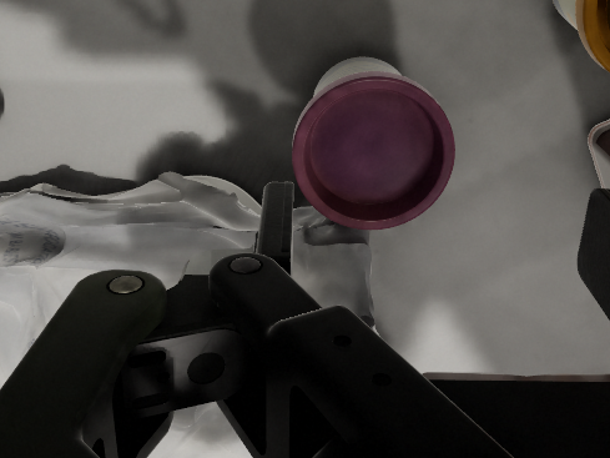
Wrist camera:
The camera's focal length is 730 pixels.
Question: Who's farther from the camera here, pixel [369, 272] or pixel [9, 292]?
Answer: Pixel [9, 292]

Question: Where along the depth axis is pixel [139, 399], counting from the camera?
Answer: Approximately 11.7 centimeters

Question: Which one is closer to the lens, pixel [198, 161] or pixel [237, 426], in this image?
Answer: Pixel [237, 426]

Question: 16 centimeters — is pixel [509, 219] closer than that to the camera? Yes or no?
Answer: No

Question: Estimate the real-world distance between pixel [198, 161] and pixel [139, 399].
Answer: Approximately 17.7 centimeters

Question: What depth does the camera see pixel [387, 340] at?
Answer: Approximately 32.3 centimeters

